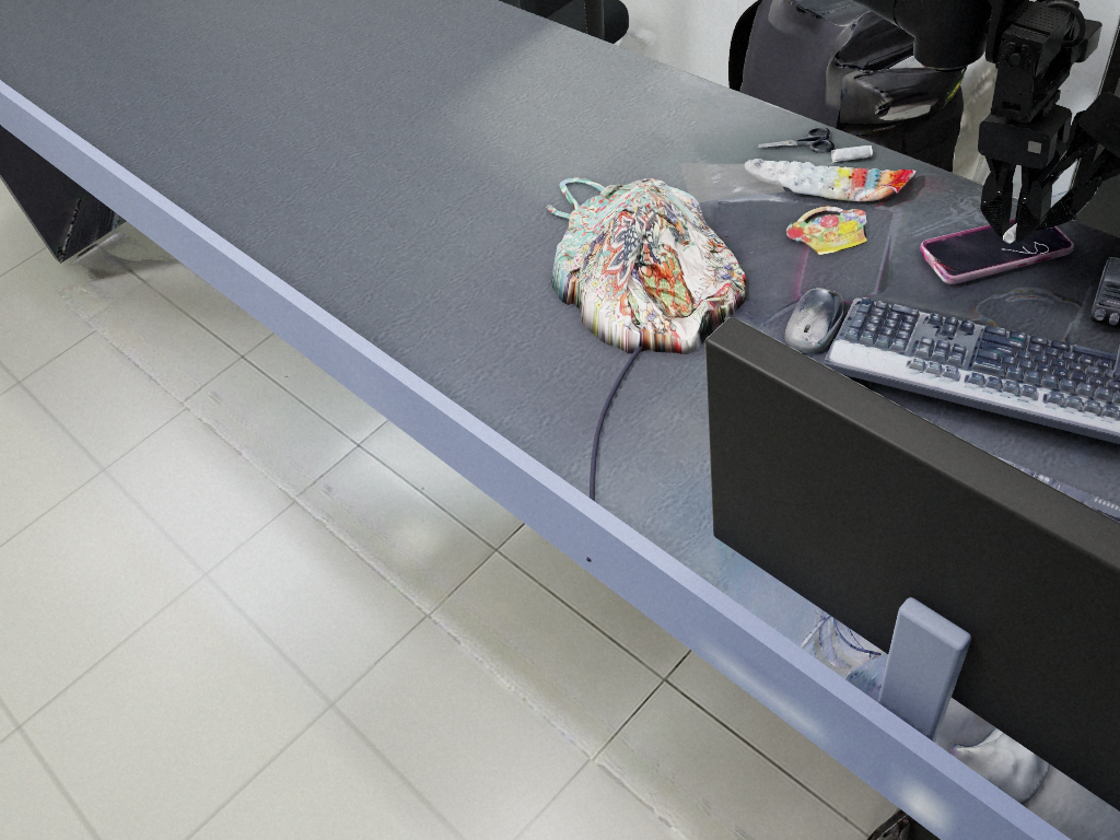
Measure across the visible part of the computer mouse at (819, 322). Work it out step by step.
Real span ≈ 5.9 cm
Edges: (794, 310), (835, 331)
Span in the image = sqrt((835 - 794)^2 + (331 - 310)^2) = 46 px
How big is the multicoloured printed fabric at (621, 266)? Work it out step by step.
Real span ≈ 25.7 cm
Edges: (553, 266), (740, 266)
Span in the image = 740 - 553 = 187 px
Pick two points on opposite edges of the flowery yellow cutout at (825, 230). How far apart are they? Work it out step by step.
Real span ≈ 10.8 cm
Edges: (786, 232), (864, 229)
Span in the image = sqrt((864 - 786)^2 + (232 - 229)^2) = 78 px
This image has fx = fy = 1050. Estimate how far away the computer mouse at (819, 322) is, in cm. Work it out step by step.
Depth = focal length * real span / span in the image = 1050 * 5.9 / 46 = 134.7 cm
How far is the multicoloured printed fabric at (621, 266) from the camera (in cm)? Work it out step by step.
Depth = focal length * real span / span in the image = 1050 * 25.7 / 187 = 144.3 cm
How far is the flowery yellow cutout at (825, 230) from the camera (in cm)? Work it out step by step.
Depth = focal length * real span / span in the image = 1050 * 10.8 / 78 = 145.4 cm
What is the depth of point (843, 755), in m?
1.017
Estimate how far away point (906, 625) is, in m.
0.836
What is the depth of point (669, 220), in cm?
141.1
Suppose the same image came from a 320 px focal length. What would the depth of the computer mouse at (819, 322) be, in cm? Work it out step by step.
Depth = focal length * real span / span in the image = 320 * 5.9 / 46 = 41.0 cm
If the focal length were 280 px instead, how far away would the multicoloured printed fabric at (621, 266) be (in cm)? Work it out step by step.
Depth = focal length * real span / span in the image = 280 * 25.7 / 187 = 38.5 cm
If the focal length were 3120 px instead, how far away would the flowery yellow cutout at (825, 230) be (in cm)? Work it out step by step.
Depth = focal length * real span / span in the image = 3120 * 10.8 / 78 = 432.0 cm
